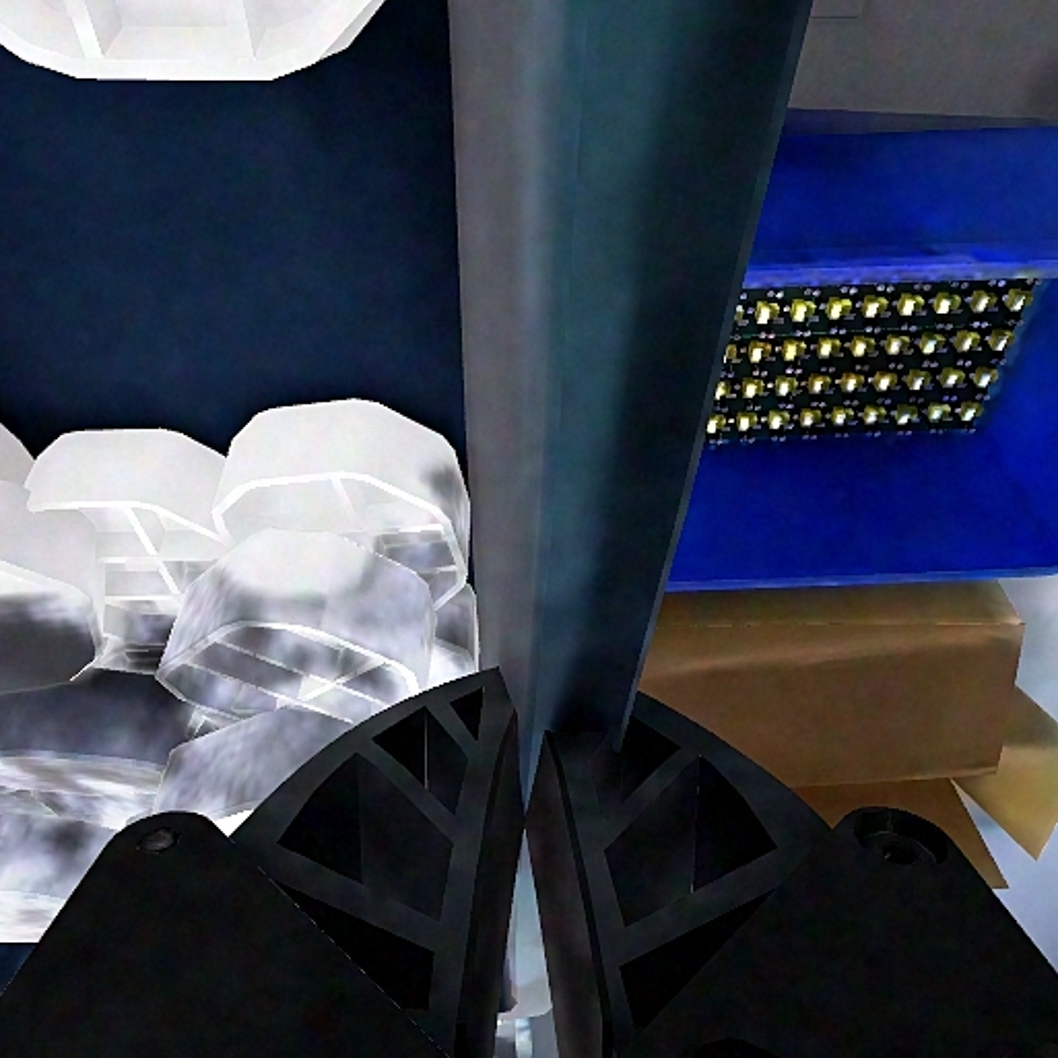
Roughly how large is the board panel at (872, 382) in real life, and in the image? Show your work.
True span ≈ 22.7 cm
Endpoints: (796, 386), (995, 377)
Apparent span = √((995 − 796)² + (386 − 377)²) = 199 px
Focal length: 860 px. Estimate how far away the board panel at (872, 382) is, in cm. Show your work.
Distance from the camera = focal length × true span / apparent span = 860 × 22.7 / 199 = 98.1 cm
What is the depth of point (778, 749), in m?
1.018
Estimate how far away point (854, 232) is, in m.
0.745
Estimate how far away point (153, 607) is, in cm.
17.2
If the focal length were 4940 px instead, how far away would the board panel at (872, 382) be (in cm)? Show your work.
Distance from the camera = focal length × true span / apparent span = 4940 × 22.7 / 199 = 563.5 cm
